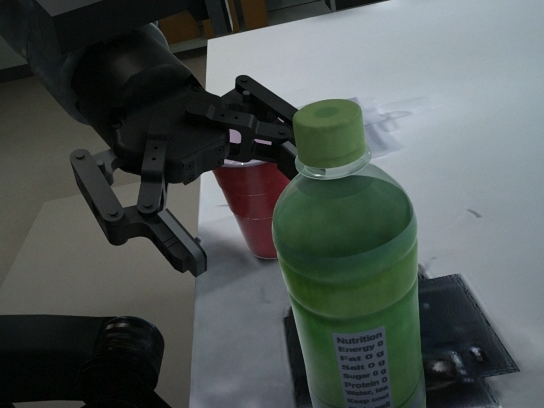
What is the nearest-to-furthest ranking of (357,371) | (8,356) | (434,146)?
(357,371) → (434,146) → (8,356)

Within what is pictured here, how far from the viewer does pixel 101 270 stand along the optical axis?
184.0 centimetres

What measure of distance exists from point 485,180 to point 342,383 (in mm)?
348

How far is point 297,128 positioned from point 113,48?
18.3 cm

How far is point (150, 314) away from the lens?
160.7cm

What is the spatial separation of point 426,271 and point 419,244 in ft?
0.120

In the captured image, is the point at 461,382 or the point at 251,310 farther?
the point at 251,310

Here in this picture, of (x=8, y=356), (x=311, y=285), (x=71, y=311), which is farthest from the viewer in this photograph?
(x=71, y=311)

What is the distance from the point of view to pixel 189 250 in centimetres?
28.6

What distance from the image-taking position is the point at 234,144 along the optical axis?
0.368 meters

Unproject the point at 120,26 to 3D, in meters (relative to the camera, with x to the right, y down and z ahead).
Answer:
(-0.091, -0.107, 0.324)

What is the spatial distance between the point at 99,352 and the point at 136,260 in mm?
1124

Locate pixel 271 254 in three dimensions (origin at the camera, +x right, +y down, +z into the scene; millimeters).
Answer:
(-1, 46, 493)

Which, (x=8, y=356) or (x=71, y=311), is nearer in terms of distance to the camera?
(x=8, y=356)

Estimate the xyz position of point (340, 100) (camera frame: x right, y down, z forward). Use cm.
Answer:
(2.9, -4.4, 22.6)

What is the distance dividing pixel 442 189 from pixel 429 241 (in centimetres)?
8.6

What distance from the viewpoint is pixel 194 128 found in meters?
0.342

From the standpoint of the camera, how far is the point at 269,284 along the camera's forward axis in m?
0.471

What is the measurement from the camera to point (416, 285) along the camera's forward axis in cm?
25.3

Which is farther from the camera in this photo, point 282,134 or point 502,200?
point 502,200

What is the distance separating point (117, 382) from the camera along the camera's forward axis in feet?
2.411

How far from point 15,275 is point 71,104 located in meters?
1.755

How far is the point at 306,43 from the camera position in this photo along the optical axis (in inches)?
40.40
